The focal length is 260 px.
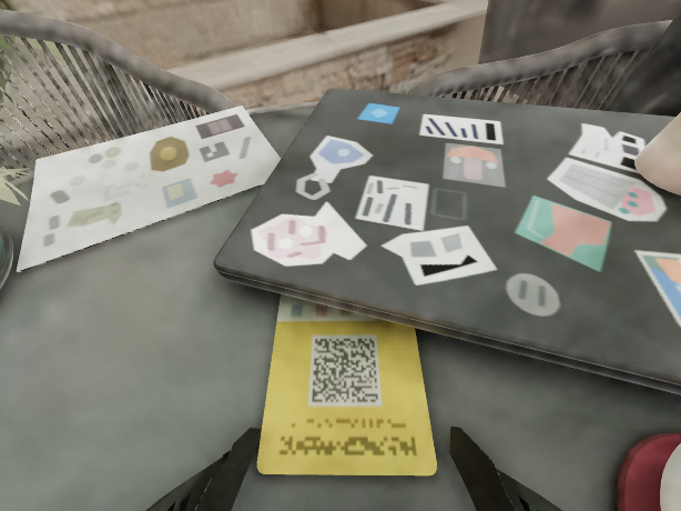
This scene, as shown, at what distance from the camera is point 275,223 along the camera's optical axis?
17.1cm

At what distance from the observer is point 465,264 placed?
0.148m

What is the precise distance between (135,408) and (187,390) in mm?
26

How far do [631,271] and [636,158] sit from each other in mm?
111

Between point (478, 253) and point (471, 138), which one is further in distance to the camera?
point (471, 138)

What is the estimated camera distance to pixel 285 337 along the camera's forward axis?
0.493 feet

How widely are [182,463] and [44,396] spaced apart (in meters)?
0.088

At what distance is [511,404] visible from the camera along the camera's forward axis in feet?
0.430

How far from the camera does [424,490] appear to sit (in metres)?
0.113

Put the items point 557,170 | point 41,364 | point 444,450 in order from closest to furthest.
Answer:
point 444,450 → point 41,364 → point 557,170

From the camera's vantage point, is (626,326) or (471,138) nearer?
(626,326)

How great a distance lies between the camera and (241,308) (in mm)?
164

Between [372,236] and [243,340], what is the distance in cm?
9.9

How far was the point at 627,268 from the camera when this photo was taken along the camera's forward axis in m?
0.144

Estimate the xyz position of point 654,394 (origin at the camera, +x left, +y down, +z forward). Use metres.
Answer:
(-0.157, 0.069, 0.133)

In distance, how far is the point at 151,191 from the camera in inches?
8.98

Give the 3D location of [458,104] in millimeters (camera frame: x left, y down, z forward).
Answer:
(-115, -147, 252)

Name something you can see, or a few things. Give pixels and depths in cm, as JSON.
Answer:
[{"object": "white sticker card", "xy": [115, 207], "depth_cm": 21.7}, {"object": "black laptop", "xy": [551, 230], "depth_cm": 16.0}, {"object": "chair", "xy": [174, 89], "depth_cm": 43.8}]
